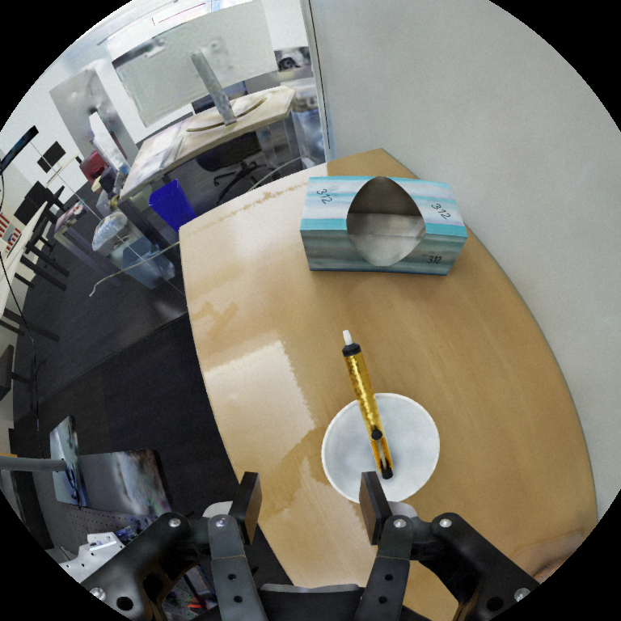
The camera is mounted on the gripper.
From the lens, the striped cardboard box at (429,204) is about 29.8 centimetres away.
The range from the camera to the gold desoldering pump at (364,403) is 22.7 centimetres.
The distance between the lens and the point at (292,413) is 31.3 centimetres.
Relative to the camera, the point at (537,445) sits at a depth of 22.4 centimetres.
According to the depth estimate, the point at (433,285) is 35.6 centimetres from the camera.
